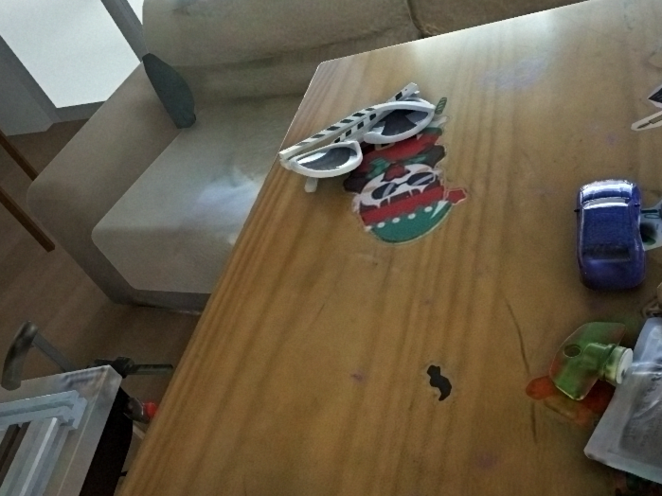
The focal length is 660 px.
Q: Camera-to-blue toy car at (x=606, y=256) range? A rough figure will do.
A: Depth: 12 inches.
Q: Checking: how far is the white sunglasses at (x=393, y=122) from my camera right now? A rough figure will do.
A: Somewhere near 19 inches.
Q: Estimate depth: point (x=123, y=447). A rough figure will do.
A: Maybe 33 inches.
